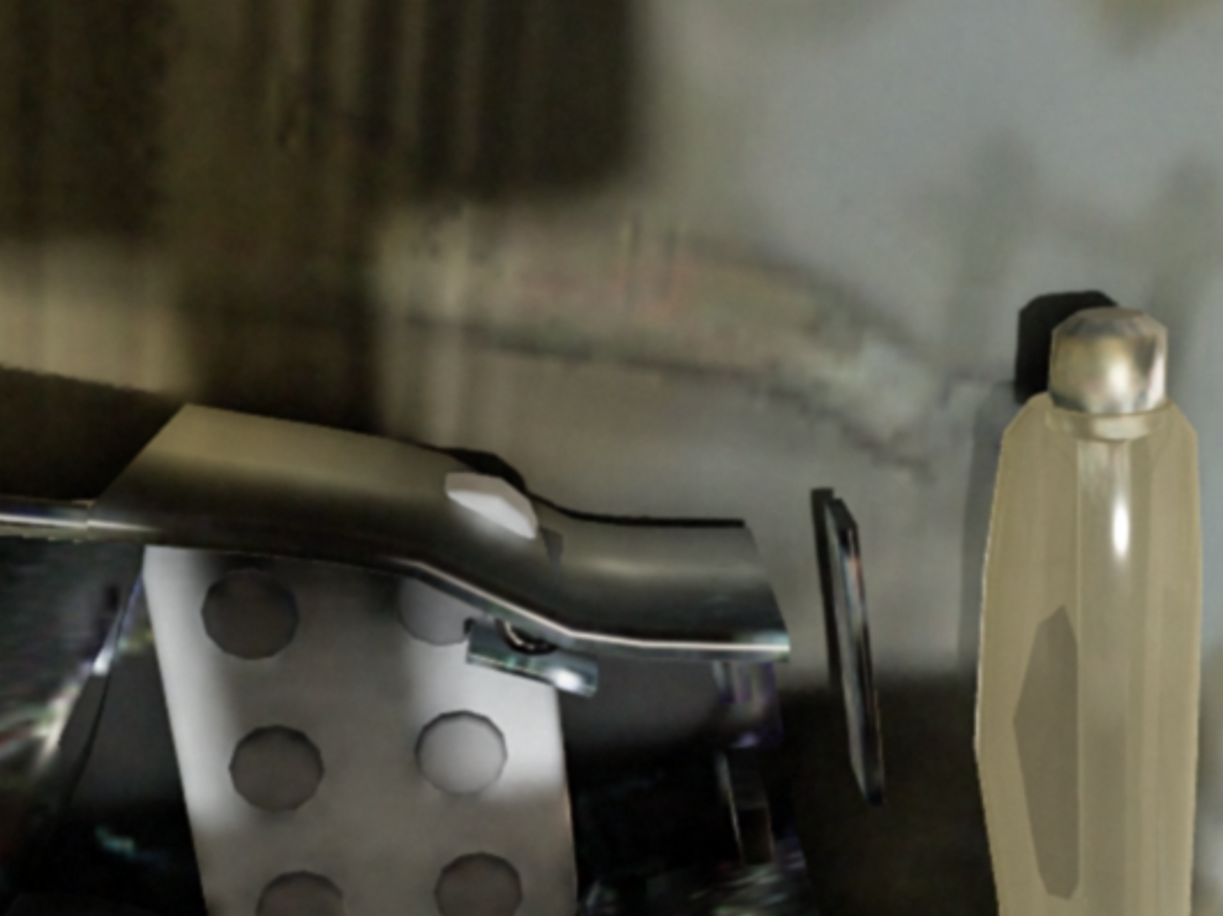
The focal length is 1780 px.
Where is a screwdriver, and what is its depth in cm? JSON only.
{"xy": [1129, 531], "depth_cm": 11.0}
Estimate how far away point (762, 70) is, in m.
0.109
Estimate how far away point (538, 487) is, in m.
0.118
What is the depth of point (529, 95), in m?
0.108
